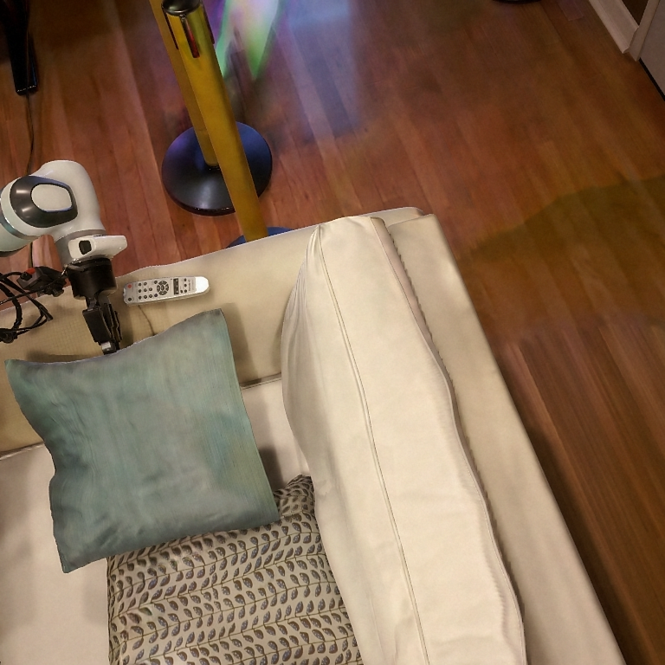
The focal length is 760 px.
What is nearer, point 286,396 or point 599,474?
point 286,396

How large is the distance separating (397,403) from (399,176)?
1.351 metres

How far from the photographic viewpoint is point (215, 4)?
2.748 m

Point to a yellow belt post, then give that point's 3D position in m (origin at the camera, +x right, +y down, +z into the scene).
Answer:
(216,101), at (-0.232, -0.460, 1.508)

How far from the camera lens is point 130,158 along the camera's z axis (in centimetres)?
248.2

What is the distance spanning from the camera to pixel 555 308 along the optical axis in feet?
7.019

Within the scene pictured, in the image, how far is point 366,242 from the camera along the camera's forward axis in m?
1.258

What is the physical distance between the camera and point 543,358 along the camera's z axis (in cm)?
207.9

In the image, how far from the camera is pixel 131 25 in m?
2.736

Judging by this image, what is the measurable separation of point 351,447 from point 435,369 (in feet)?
0.591

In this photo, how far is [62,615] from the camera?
4.643ft

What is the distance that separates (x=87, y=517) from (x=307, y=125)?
159.6 centimetres

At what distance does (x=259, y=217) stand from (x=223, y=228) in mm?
457

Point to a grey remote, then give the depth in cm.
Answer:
(153,287), 146.7 cm

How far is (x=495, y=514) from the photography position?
3.762 ft

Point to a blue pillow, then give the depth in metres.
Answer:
(125, 447), 1.224 metres

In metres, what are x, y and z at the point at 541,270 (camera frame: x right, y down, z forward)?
(0.607, -0.180, 2.193)

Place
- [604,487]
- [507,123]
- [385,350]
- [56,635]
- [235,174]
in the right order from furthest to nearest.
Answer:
[507,123], [604,487], [235,174], [56,635], [385,350]

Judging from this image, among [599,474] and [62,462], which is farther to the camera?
[599,474]

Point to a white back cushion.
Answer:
(410,490)

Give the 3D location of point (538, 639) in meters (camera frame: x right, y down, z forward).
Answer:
(0.294, 0.439, 1.081)
